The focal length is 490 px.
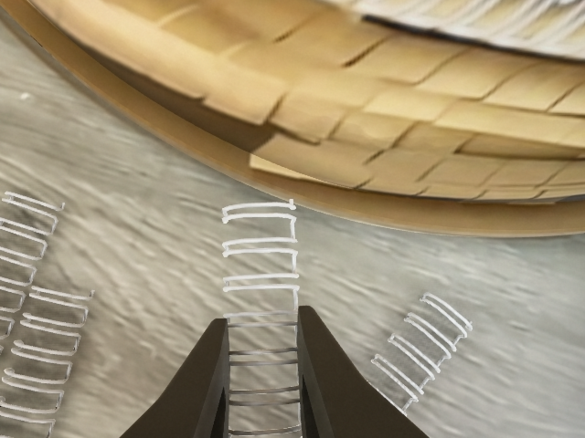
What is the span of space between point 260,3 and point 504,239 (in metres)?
0.114

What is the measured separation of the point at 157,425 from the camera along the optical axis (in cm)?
7.0

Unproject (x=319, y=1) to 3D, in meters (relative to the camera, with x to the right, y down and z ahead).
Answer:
(0.005, -0.043, 0.096)

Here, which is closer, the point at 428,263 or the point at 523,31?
the point at 523,31

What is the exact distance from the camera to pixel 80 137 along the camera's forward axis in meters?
0.167

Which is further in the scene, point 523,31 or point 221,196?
point 221,196

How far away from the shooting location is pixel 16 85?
17.0 cm

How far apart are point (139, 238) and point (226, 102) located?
57 millimetres

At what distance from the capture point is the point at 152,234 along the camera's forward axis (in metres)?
0.162

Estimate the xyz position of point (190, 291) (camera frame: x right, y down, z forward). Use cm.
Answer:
(-3.3, 2.4, 15.9)

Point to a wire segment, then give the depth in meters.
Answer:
(237, 241), 0.115 meters

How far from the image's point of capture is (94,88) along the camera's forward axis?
15.7cm

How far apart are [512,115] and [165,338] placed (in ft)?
0.388

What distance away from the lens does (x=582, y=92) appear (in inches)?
4.35

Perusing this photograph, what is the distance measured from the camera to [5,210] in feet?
0.529

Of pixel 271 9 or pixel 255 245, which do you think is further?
pixel 255 245

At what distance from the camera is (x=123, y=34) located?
5.17 inches

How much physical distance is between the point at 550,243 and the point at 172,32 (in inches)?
5.41
